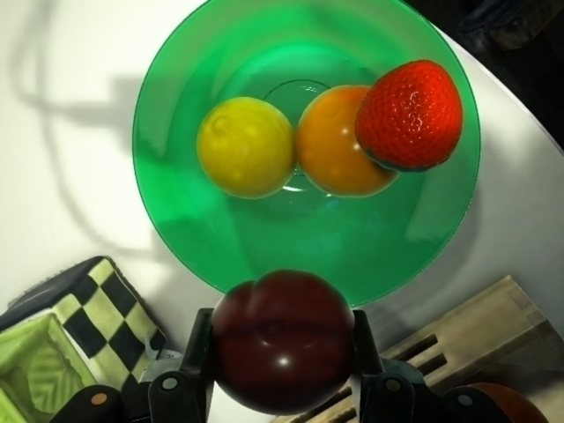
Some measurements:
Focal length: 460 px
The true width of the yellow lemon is 5.1 cm.
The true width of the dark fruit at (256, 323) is 4.6 cm.
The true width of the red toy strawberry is 4.5 cm.
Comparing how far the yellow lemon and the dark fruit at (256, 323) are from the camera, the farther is the yellow lemon.
